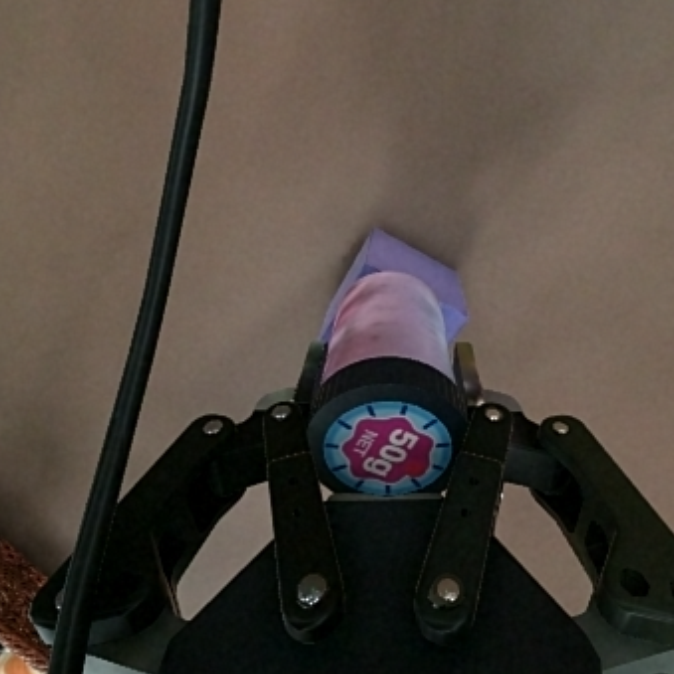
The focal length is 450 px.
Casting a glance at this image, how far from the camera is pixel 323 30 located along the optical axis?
0.704 ft

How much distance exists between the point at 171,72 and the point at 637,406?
36.6cm

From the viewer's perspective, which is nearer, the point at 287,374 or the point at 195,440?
the point at 195,440

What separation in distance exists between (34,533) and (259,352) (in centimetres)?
28.8

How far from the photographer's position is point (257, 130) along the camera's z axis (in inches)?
9.69

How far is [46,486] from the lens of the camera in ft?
1.38

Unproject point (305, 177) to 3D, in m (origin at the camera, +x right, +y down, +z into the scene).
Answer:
(-0.016, -0.095, 0.255)

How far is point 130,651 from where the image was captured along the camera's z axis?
0.10 m

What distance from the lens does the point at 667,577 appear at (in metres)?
0.09

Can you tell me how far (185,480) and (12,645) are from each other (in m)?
0.41

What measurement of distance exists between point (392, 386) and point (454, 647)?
0.194 feet

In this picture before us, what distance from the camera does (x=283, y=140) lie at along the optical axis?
246 millimetres

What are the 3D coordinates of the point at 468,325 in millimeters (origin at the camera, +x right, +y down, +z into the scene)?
(91, -11, 289)

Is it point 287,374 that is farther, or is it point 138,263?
point 287,374

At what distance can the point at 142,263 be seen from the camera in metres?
0.30

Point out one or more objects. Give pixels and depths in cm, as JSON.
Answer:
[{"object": "small jar", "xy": [384, 321], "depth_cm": 15.8}]

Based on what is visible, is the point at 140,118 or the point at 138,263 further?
the point at 138,263

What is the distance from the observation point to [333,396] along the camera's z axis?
0.13m
